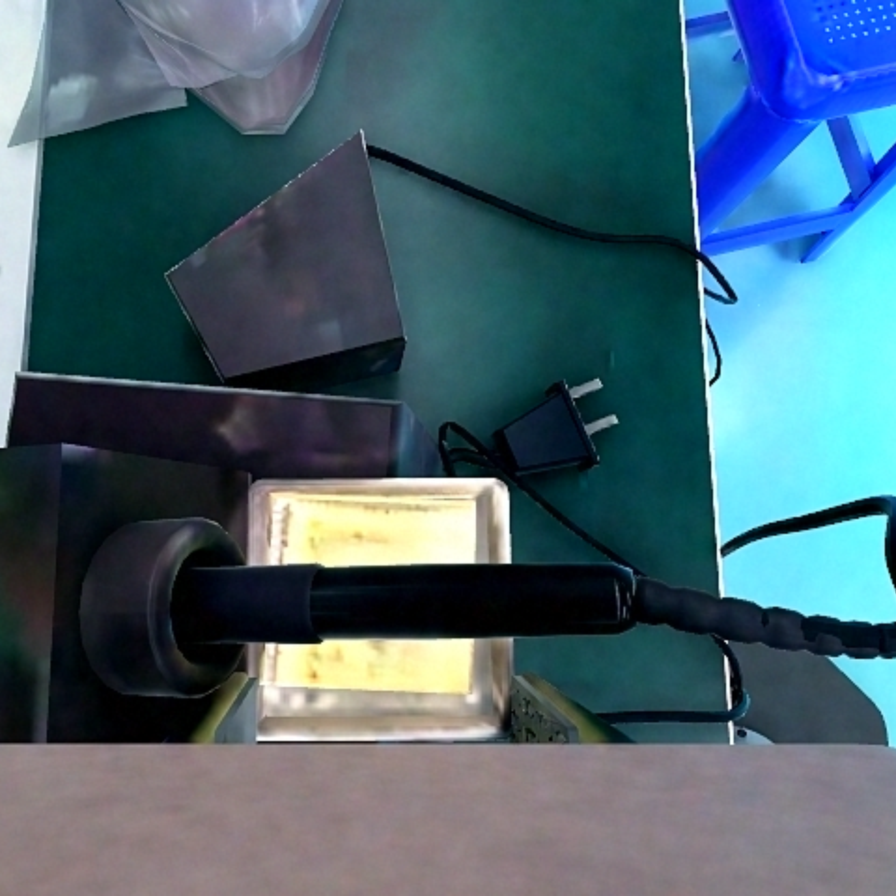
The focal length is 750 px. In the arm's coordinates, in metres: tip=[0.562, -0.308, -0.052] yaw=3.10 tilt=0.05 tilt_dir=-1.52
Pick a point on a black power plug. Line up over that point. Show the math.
Black power plug: at (538, 447)
Going straight down, the gripper lands at: (382, 714)
Gap right in the image: about 0.066 m
Gap up in the image: about 0.087 m
Image right, in the arm's axes = (cos(yaw), sin(yaw)) = (cos(3.10), sin(3.10)) = (-0.999, 0.042)
Image up, in the arm's axes = (-sin(yaw), cos(yaw)) = (-0.042, -0.999)
Move = gap right * image right + gap up * image up = 0.066 * (-0.999, 0.042) + 0.087 * (-0.042, -0.999) = (-0.070, -0.084) m
New position = tip + move = (0.562, -0.308) + (-0.070, -0.084) = (0.492, -0.392) m
Distance to move = sqrt((-0.070)^2 + (-0.084)^2) = 0.109 m
Lined up already (within 0.02 m)? 0.109 >= 0.02, so no
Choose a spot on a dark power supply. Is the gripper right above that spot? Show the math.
Dark power supply: at (277, 318)
Going straight down, the gripper lands at: (382, 714)
Gap right in the image: about -0.037 m
Gap up in the image: about 0.132 m
Image right, in the arm's axes = (cos(yaw), sin(yaw)) = (cos(3.10), sin(3.10)) = (-0.999, 0.042)
Image up, in the arm's axes = (-sin(yaw), cos(yaw)) = (-0.042, -0.999)
Move = gap right * image right + gap up * image up = -0.037 * (-0.999, 0.042) + 0.132 * (-0.042, -0.999) = (0.031, -0.133) m
New position = tip + move = (0.562, -0.308) + (0.031, -0.133) = (0.593, -0.441) m
Distance to move = sqrt(0.031^2 + (-0.133)^2) = 0.137 m
Lined up (within 0.02 m)? 0.137 >= 0.02, so no
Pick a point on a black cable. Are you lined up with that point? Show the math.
Black cable: at (611, 238)
Going straight down, the gripper lands at: (382, 714)
Gap right in the image: about 0.107 m
Gap up in the image: about 0.183 m
Image right, in the arm's axes = (cos(yaw), sin(yaw)) = (cos(3.10), sin(3.10)) = (-0.999, 0.042)
Image up, in the arm's axes = (-sin(yaw), cos(yaw)) = (-0.042, -0.999)
Move = gap right * image right + gap up * image up = 0.107 * (-0.999, 0.042) + 0.183 * (-0.042, -0.999) = (-0.115, -0.178) m
New position = tip + move = (0.562, -0.308) + (-0.115, -0.178) = (0.447, -0.486) m
Distance to move = sqrt((-0.115)^2 + (-0.178)^2) = 0.212 m
Lined up (within 0.02 m)? 0.212 >= 0.02, so no
